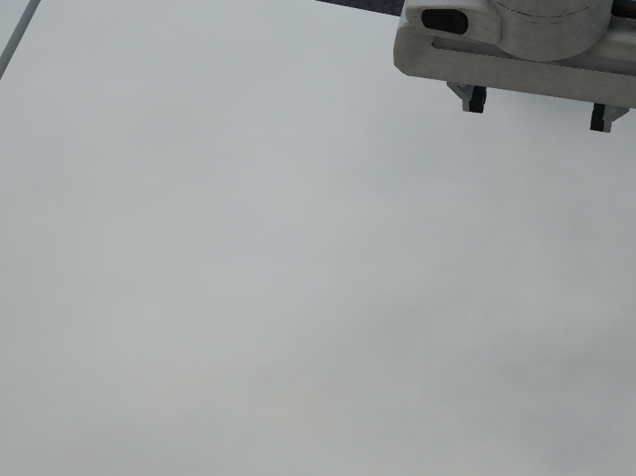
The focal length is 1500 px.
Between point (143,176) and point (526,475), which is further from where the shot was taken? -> point (143,176)
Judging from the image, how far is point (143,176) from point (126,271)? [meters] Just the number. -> 0.10
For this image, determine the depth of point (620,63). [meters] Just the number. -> 0.99
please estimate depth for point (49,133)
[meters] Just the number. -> 1.50
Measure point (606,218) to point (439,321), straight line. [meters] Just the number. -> 0.18
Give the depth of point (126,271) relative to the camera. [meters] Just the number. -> 1.41
